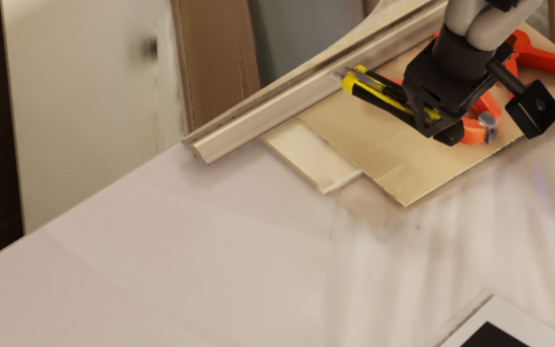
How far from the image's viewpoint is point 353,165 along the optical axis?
8.297 ft

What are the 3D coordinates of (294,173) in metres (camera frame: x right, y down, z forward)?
(0.018, 0.000, 2.529)

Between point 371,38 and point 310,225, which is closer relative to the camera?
point 310,225

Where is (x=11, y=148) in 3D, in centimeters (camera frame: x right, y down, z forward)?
(-38.4, -3.7, 359.3)

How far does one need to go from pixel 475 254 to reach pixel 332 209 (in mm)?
152

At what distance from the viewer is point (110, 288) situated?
241.0 centimetres

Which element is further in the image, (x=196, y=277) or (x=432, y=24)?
(x=432, y=24)

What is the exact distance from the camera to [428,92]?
94.29 inches

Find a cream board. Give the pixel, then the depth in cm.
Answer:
(326, 170), 252.2 cm

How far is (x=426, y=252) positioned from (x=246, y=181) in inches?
7.91

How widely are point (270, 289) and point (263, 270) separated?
1.00 inches

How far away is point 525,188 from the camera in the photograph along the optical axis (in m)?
2.52

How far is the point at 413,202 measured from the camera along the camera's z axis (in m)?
2.50

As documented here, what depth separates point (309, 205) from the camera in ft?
8.19

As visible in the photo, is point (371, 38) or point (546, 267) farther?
point (371, 38)

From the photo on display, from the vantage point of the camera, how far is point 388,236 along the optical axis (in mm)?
2471

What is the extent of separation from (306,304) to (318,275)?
41mm

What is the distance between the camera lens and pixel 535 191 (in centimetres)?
252.2
